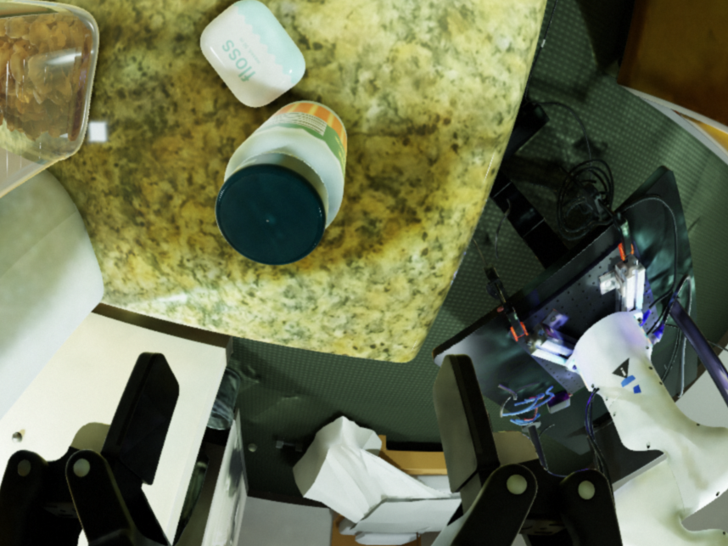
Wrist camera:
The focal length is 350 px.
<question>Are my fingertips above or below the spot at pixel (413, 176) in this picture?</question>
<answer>Below.</answer>
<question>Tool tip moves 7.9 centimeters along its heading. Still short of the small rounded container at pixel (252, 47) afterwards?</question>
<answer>Yes.</answer>
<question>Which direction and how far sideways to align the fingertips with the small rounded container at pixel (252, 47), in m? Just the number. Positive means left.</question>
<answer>+0.032</answer>
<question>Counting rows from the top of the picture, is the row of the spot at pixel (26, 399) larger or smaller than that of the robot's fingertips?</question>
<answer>Larger.</answer>
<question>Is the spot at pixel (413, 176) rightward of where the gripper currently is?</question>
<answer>Yes.</answer>
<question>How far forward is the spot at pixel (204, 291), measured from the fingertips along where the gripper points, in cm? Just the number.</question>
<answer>13.8</answer>
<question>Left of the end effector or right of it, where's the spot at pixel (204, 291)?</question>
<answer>left</answer>
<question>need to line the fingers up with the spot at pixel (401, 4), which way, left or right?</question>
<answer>right</answer>
